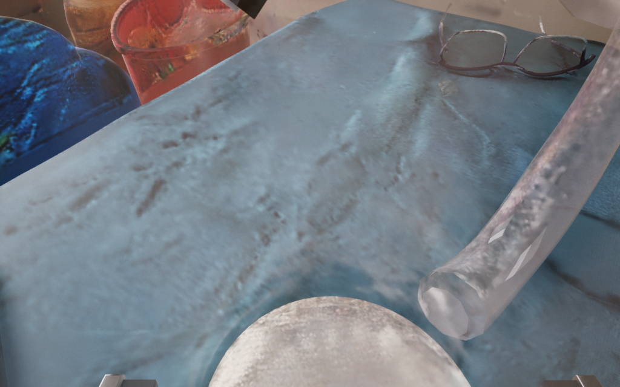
From where the picture was taken, the surface at <264, 1> is about 6.8 centimeters away.
A string stretched from the surface at <257, 7> to the surface at <247, 1> would measure 0.2 centimeters.
Measured from the camera, the surface at <266, 1> is 6.8 centimeters away.
